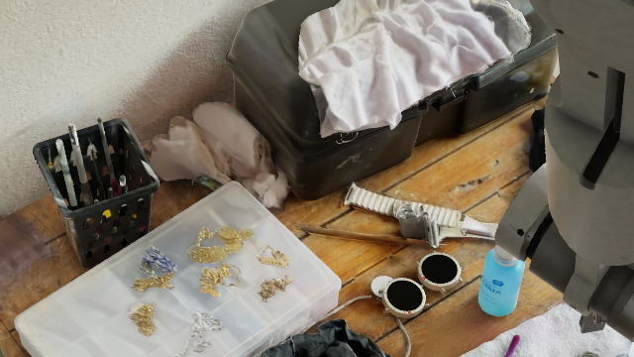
> Camera-to-clear organiser box at pixel [247, 319] range? Roughly is fine.
About 1.5 m.
> Work out how far the surface at [115, 251] is from the surface at [292, 148]. Roughly is fine.
About 0.2 m.
> i need the depth for the blue bottle at pixel [502, 283]
Roughly is fine.
About 1.5 m.
> Range to the ribbed white watch strap at pixel [389, 204]? Roughly is fine.
About 1.6 m.
> is the surface at [534, 270] nearer to camera compared to the white rags at pixel [382, 73]
Yes.
